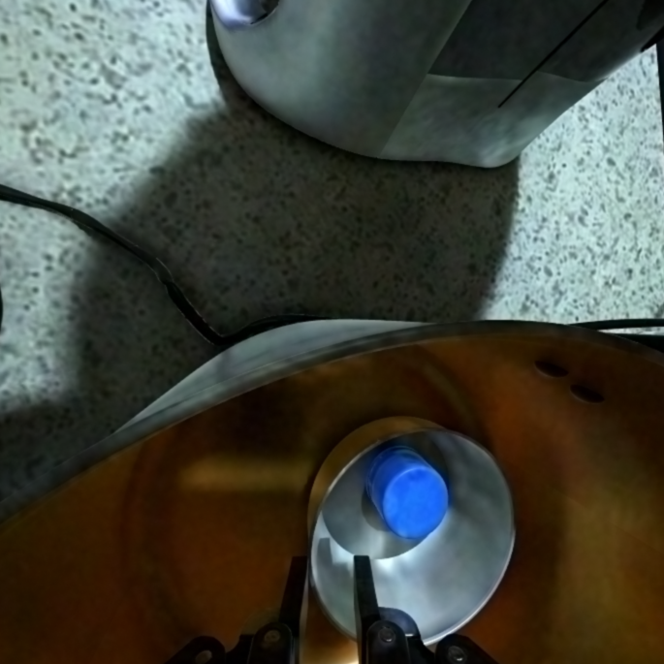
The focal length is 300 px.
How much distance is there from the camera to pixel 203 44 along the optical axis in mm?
159

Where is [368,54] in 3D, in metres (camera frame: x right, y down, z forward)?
(0.015, -0.110, 0.117)

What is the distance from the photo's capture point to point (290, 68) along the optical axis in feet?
0.436

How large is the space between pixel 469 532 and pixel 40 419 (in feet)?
0.811

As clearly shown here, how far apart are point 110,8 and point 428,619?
35.8 cm

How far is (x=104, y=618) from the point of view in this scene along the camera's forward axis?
0.433 ft

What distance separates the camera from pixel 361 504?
0.607ft

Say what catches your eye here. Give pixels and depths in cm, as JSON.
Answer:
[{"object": "black power cord", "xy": [72, 211], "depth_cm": 14.6}]

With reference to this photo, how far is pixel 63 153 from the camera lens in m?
0.149

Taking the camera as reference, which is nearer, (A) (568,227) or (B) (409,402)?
(B) (409,402)

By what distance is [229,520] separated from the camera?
0.171 m

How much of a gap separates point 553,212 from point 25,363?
0.331 m

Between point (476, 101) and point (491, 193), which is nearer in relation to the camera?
point (476, 101)

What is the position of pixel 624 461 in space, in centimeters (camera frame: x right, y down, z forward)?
(10.7, 4.7, 11.0)

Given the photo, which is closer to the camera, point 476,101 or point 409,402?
point 476,101

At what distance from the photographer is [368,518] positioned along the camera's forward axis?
7.34 inches

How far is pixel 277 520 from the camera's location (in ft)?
0.578

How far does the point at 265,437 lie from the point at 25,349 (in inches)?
5.03
